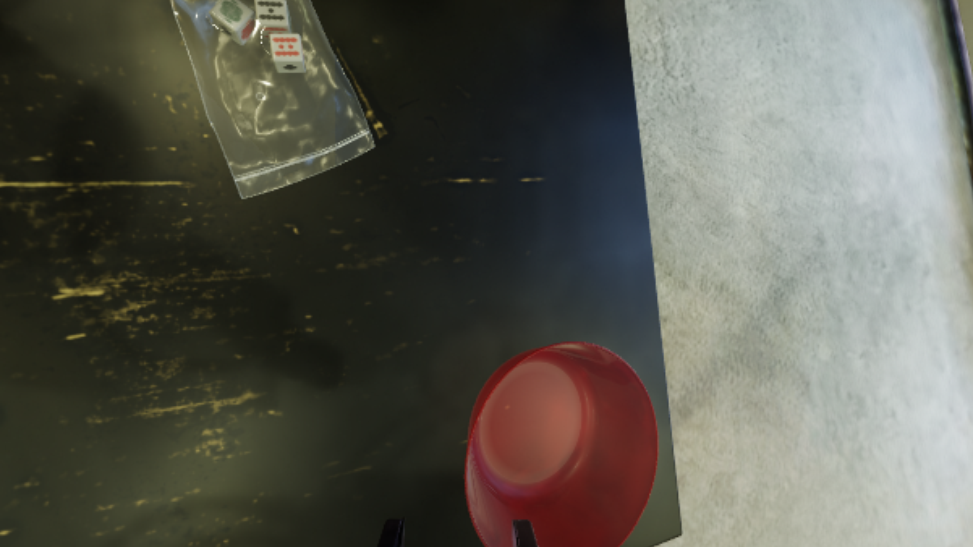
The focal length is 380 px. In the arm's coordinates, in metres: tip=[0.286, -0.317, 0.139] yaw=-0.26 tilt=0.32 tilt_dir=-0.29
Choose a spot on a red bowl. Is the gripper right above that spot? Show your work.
Red bowl: pixel (546, 453)
Going straight down, the gripper lands at: (417, 441)
Error right in the image ≈ 0.086 m
Error up in the image ≈ -0.019 m
Image right, in the arm's axes = (cos(yaw), sin(yaw)) = (cos(-0.26), sin(-0.26)) = (0.966, -0.257)
Image up, in the arm's axes = (-sin(yaw), cos(yaw)) = (0.257, 0.966)
Move = error right × image right + error up × image up = 0.086 × (0.966, -0.257) + (-0.019) × (0.257, 0.966) = (0.078, -0.040) m
Target = tip + move = (0.286, -0.317) + (0.078, -0.040) = (0.364, -0.357) m
Length of the move = √(0.078² + (-0.040)²) = 0.088 m
Lined up (within 0.02 m)? 0.088 ≥ 0.02, so no
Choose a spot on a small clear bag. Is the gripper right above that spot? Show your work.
Small clear bag: pixel (280, 65)
Going straight down, the gripper lands at: (417, 441)
Error right in the image ≈ -0.082 m
Error up in the image ≈ 0.213 m
Image right, in the arm's axes = (cos(yaw), sin(yaw)) = (cos(-0.26), sin(-0.26)) = (0.966, -0.257)
Image up, in the arm's axes = (-sin(yaw), cos(yaw)) = (0.257, 0.966)
Move = error right × image right + error up × image up = -0.082 × (0.966, -0.257) + 0.213 × (0.257, 0.966) = (-0.024, 0.227) m
Target = tip + move = (0.286, -0.317) + (-0.024, 0.227) = (0.262, -0.090) m
Length of the move = √((-0.024)² + 0.227²) = 0.228 m
Lined up (within 0.02 m)? 0.228 ≥ 0.02, so no
